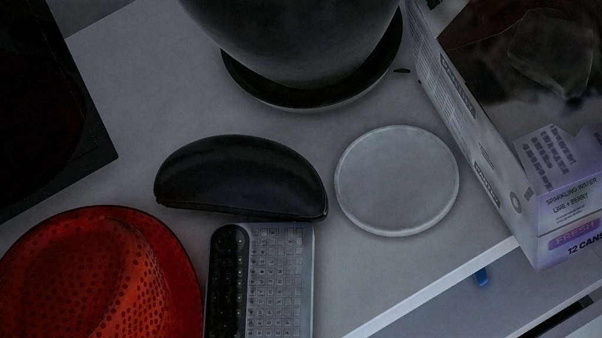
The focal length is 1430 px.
3 m — is the round dish seen at (391, 193) closer than that to the camera? Answer yes or no.
yes

3.4 m — is the spot at pixel (447, 331) closer than that to the camera? Answer yes or no.
yes

0.9 m — is the spot at pixel (565, 253) closer than that to the camera? Answer yes or no.
no

